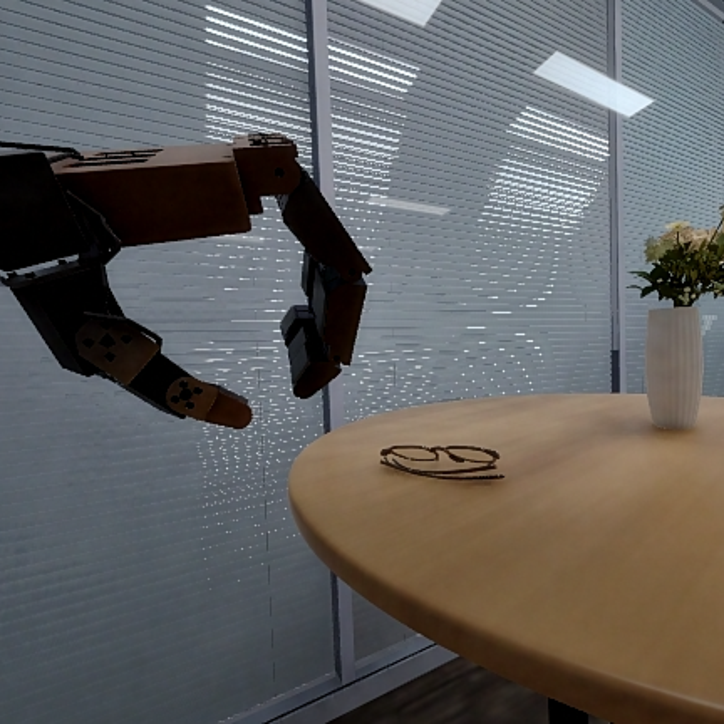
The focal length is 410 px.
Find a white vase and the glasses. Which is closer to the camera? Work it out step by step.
White vase: at (674, 374), depth ≈ 62.8 cm
Glasses: at (399, 451), depth ≈ 49.7 cm
Depths: 49.7 < 62.8
Answer: glasses
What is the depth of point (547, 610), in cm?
22.4
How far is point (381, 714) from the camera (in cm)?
99.5
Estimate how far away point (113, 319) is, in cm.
18.2
